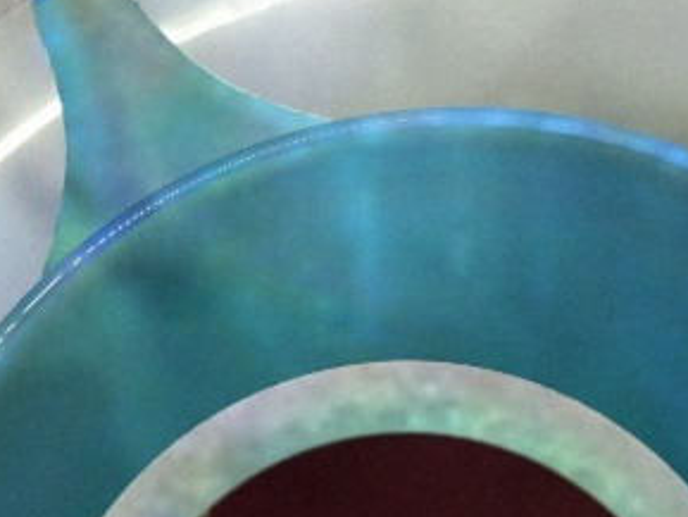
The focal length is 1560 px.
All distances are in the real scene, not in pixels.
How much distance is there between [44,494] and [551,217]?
2.10 inches

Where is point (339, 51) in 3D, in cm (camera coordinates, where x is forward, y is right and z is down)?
(19.8, -0.1, -2.6)

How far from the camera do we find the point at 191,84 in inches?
5.44

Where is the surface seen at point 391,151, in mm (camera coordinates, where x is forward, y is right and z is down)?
(138, 4, -9)

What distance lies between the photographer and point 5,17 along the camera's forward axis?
0.195 m

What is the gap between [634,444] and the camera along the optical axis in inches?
4.24

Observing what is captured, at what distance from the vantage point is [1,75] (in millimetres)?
194

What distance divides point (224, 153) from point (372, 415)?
0.036 m

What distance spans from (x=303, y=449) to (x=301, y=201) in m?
0.038

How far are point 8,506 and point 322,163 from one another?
0.041 metres

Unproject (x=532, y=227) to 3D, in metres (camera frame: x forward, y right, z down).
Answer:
(0.147, 0.018, -0.003)

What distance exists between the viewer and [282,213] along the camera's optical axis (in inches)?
5.59

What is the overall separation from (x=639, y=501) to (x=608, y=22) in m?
0.103

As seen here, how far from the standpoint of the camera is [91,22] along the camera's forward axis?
0.461ft

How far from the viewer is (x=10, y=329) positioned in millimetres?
131

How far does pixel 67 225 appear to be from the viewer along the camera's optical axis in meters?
0.135

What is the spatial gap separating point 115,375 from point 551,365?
0.165 feet

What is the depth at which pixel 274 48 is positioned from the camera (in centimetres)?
19.7
